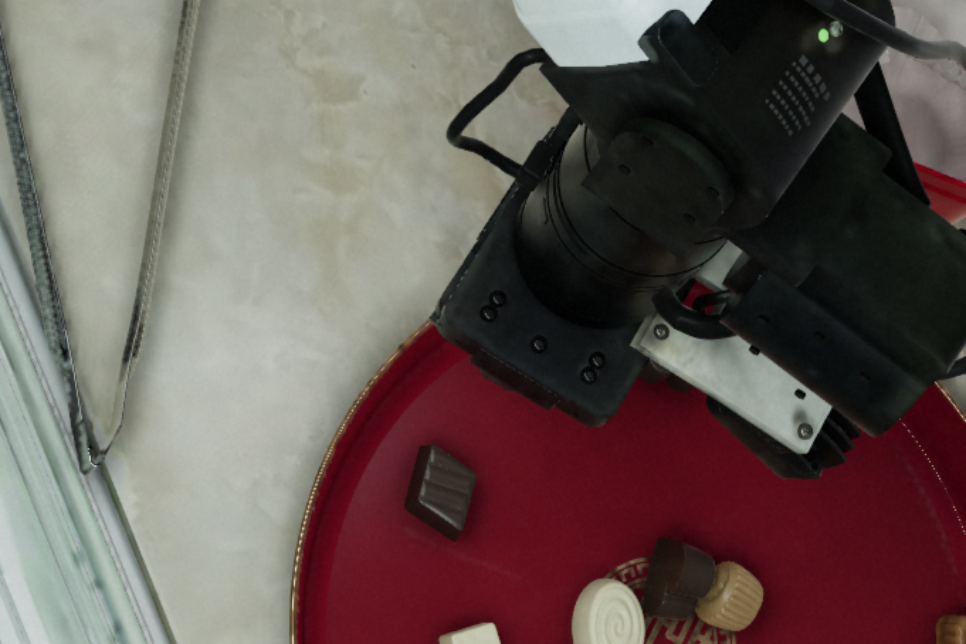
the dark chocolate at column 436, row 478 width, estimated (inches): 1
the dark chocolate at column 436, row 478 depth (from camera) (inches): 39
